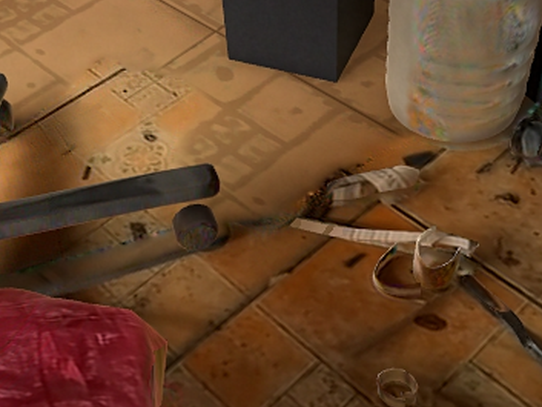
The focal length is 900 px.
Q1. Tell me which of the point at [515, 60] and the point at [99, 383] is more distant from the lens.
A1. the point at [515, 60]

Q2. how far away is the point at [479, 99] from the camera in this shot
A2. roughly 921 mm

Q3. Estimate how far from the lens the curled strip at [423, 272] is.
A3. roughly 846 mm

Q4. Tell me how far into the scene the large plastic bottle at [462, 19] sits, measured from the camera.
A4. roughly 841 mm

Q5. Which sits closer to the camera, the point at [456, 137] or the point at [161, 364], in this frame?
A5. the point at [161, 364]

